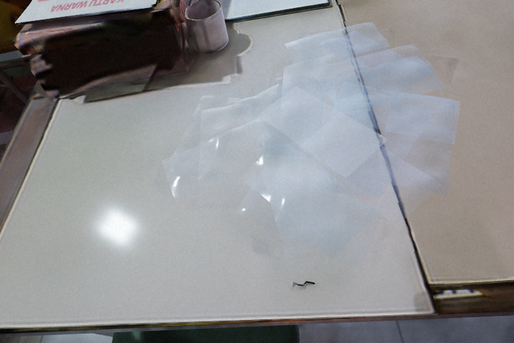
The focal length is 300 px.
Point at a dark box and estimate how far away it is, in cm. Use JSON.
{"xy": [172, 44], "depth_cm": 44.1}
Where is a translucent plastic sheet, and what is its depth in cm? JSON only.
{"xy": [352, 146], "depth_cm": 33.4}
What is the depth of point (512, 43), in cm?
40.0
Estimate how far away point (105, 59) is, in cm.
45.8
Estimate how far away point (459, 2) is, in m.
0.460
